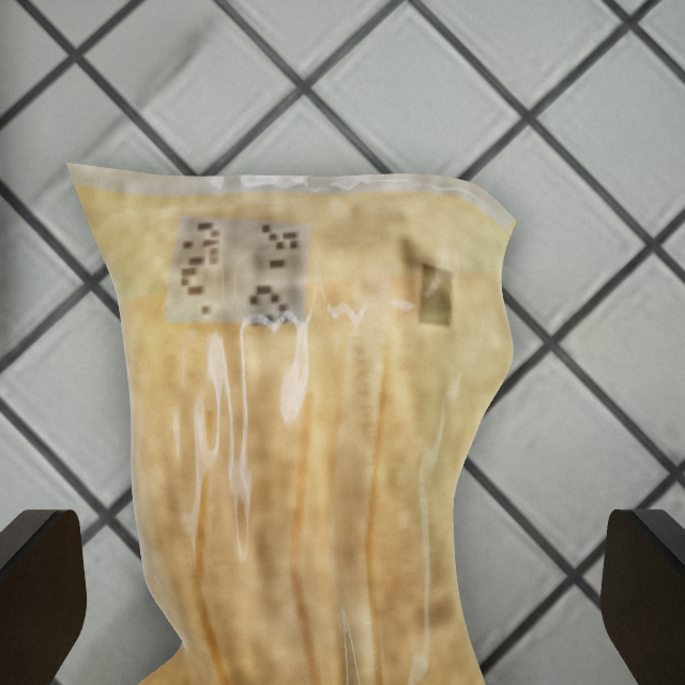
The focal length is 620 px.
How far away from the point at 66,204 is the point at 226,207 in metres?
0.050

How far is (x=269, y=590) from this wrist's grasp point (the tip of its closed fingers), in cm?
3.0

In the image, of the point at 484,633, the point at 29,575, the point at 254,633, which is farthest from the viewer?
the point at 484,633

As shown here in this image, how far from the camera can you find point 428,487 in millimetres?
132

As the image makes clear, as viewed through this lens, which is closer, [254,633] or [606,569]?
[606,569]

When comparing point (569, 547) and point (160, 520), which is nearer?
point (160, 520)

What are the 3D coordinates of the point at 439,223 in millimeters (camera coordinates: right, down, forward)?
(22, -27, 141)

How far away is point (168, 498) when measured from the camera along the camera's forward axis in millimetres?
131

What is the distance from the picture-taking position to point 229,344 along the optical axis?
0.428 ft

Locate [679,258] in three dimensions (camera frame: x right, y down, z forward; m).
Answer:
(0.090, -0.022, 0.166)

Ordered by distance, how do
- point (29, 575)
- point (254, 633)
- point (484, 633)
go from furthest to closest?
point (484, 633), point (254, 633), point (29, 575)

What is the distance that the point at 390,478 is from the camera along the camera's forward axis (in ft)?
0.427

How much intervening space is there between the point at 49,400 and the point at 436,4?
147 millimetres

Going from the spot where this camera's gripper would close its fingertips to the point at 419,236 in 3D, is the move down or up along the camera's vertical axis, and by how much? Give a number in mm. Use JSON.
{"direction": "up", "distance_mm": 58}

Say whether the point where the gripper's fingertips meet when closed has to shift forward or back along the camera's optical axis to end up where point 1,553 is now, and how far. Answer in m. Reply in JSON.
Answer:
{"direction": "back", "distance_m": 0.024}

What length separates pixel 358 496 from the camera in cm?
13.0

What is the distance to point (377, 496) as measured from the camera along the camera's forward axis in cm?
13.0

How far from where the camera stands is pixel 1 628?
77 millimetres

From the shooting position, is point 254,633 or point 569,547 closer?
point 254,633

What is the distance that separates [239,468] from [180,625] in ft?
0.124

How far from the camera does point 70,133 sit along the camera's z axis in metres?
0.164

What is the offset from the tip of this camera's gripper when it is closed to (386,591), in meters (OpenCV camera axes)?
(0.009, 0.017, 0.022)

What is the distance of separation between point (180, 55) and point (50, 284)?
0.228 feet

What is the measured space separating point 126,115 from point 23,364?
0.071m

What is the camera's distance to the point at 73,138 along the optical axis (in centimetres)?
16.4

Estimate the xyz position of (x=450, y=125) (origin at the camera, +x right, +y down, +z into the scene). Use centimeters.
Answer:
(2.9, -5.8, 16.6)

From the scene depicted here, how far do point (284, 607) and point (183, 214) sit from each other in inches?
3.50
